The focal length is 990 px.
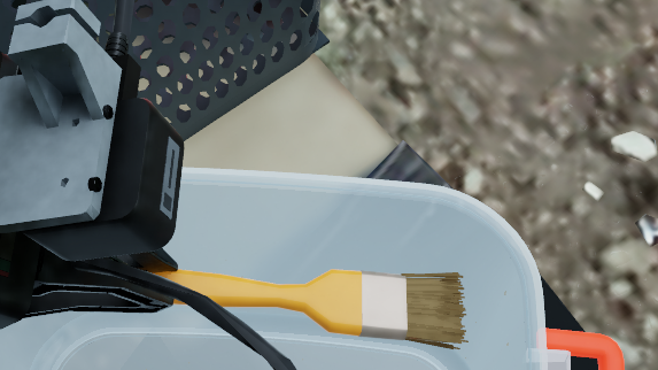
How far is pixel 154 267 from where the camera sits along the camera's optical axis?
0.397 metres

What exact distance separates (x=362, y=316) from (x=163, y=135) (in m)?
0.148

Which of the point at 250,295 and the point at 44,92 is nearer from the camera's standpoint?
the point at 44,92

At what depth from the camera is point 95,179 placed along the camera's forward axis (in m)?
0.277

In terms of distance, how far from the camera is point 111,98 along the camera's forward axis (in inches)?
11.54

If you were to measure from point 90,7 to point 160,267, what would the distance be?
0.454 meters

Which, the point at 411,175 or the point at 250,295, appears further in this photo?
the point at 411,175

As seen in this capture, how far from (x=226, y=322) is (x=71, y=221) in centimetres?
7.3

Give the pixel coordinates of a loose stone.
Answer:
(647, 145)

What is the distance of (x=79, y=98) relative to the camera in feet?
0.966

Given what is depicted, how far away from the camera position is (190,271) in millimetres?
406

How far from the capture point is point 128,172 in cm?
28.5

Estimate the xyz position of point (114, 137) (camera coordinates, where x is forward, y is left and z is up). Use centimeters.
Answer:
(29.3, 6.4, 1.4)

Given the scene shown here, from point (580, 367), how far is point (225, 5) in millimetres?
319

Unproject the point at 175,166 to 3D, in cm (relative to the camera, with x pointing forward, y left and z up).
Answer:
(30.2, 4.7, 0.6)

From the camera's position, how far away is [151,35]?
1.979 feet

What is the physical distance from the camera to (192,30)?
62.8 cm

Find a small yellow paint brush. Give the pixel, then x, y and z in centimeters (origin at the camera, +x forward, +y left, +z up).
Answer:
[423,315], at (41.8, -4.0, -5.5)
